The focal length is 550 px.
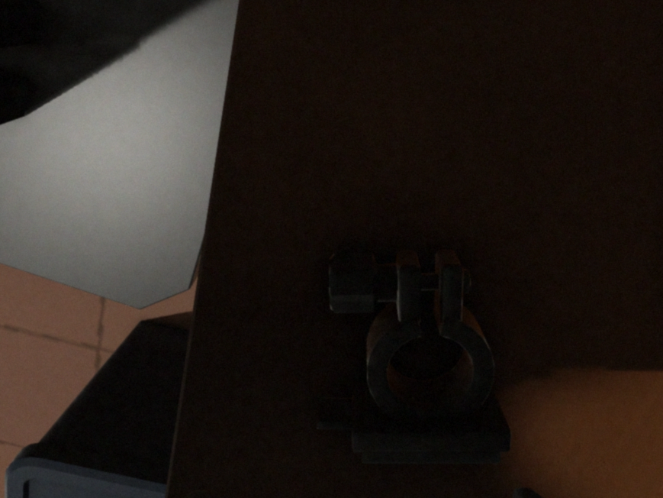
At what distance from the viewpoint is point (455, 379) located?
12.6cm

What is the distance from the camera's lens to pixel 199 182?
2.457ft

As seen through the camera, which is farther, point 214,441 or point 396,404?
point 214,441

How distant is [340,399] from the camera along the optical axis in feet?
0.433

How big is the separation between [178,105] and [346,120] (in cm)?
64.6

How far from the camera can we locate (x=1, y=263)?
815 millimetres

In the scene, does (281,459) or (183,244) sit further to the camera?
(183,244)

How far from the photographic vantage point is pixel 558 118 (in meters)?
0.110

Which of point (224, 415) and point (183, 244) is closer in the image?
point (224, 415)

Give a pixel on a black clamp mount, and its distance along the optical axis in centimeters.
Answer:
[466, 421], 12.0 centimeters

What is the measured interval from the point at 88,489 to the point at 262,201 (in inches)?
31.91

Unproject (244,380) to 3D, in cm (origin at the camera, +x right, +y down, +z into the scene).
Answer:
(-2.2, 3.3, 14.0)

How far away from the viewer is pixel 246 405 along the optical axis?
143mm

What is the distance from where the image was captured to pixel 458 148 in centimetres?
11.3

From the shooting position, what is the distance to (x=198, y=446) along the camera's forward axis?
15.0cm

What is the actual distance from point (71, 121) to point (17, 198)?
0.471 feet

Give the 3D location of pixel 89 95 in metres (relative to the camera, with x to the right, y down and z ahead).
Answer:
(-0.306, -0.194, 0.708)

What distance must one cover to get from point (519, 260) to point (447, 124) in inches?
1.38
